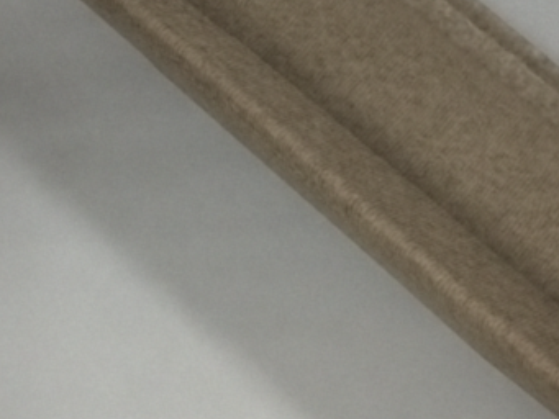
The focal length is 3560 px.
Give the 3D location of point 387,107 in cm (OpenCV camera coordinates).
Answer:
(4.4, -4.1, 144.2)

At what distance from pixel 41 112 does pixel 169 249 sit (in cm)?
9.1

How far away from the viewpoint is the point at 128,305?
1.445m

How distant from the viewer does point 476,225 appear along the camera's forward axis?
4.622ft

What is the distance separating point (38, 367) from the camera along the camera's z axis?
1445 mm

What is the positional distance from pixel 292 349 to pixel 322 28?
13.9 cm

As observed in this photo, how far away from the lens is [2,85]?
4.940 ft

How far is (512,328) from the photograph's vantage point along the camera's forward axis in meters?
1.305

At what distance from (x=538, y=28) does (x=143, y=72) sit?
6.63 inches

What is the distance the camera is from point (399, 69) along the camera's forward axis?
4.747 ft

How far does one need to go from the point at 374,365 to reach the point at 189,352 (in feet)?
0.255

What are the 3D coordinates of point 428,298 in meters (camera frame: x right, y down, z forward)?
(0.056, 0.034, 1.339)

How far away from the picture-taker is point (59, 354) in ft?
4.739

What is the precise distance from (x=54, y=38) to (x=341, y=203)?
0.211 m

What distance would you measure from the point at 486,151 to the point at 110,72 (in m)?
0.173

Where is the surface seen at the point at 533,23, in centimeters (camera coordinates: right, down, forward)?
(10.3, -7.6, 144.9)

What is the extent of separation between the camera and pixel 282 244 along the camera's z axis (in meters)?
1.438

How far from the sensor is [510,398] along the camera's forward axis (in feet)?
4.536
